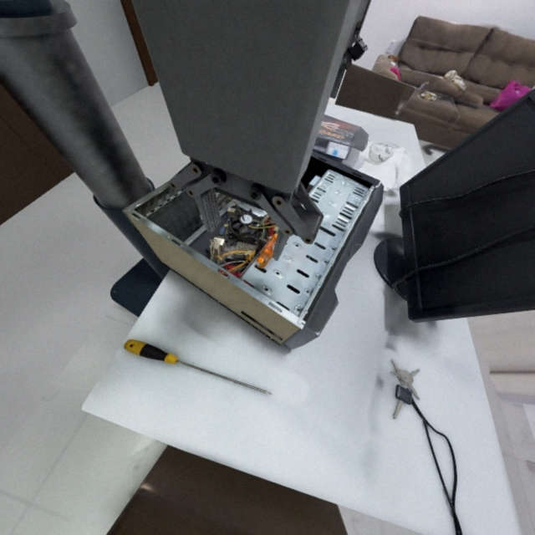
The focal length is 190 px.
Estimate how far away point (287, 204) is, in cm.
14.6
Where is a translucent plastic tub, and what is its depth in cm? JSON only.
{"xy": [376, 158], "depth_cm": 73.6}
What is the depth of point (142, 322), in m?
0.417
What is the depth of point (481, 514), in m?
0.324
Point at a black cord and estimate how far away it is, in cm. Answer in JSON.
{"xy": [451, 504], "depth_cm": 31.9}
